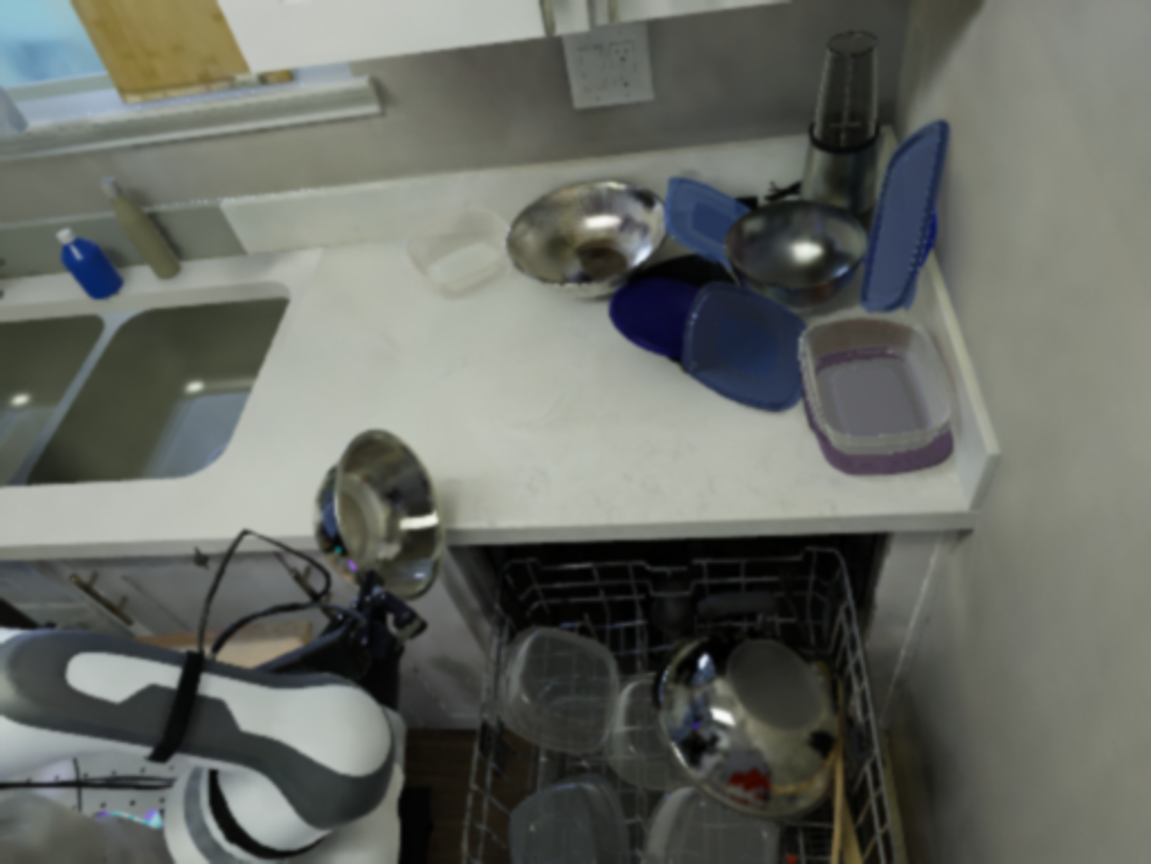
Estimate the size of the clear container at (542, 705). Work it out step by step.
Physical size ≈ 18.2 cm
Edges: (500, 670), (617, 709)
Apparent size = √((617 - 500)² + (709 - 670)²) = 123 px
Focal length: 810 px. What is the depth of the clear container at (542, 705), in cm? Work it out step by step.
Distance = focal length × physical size / apparent size = 810 × 18.2 / 123 = 119.9 cm
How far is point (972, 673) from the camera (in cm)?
100.5
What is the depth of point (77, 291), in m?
1.552
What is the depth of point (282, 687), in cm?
54.2
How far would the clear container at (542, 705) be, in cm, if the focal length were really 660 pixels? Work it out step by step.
Distance = focal length × physical size / apparent size = 660 × 18.2 / 123 = 97.7 cm
